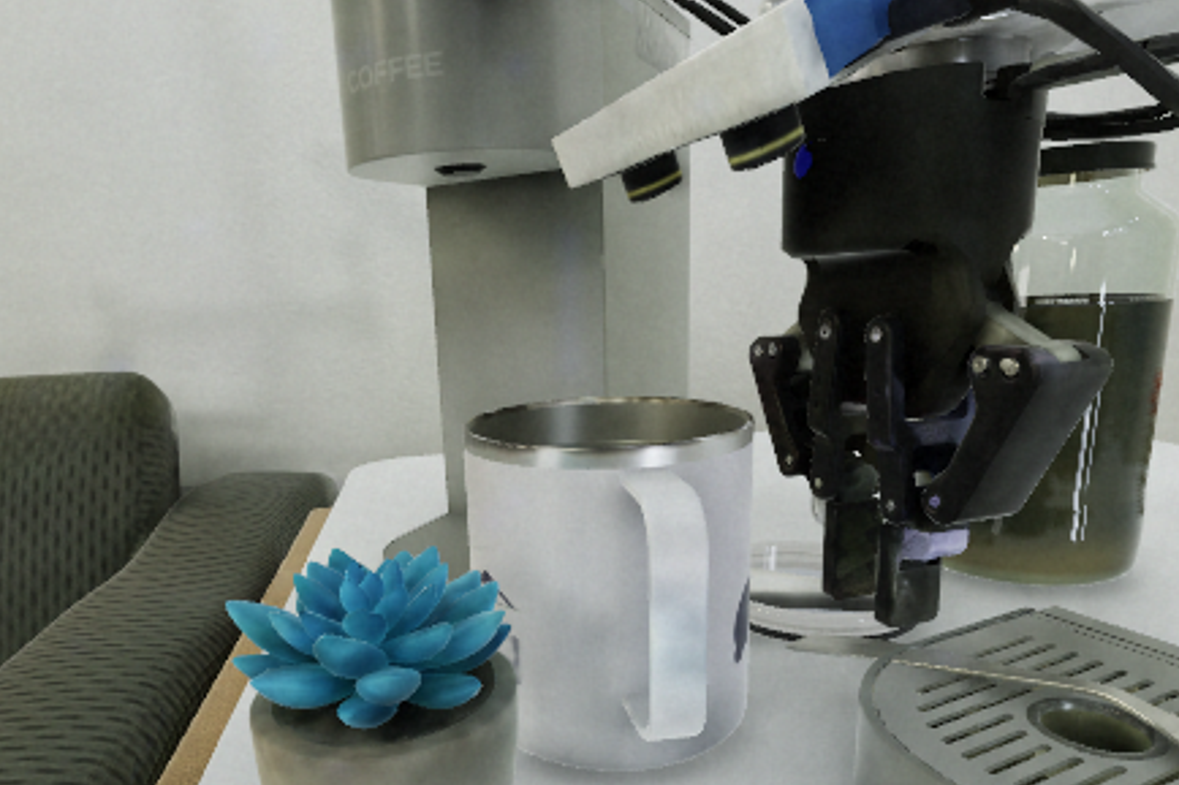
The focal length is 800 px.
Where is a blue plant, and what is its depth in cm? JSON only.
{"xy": [387, 775], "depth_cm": 15.6}
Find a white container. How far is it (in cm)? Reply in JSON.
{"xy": [661, 550], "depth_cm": 18.2}
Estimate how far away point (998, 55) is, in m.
0.225
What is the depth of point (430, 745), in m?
0.159
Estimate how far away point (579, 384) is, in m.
0.432
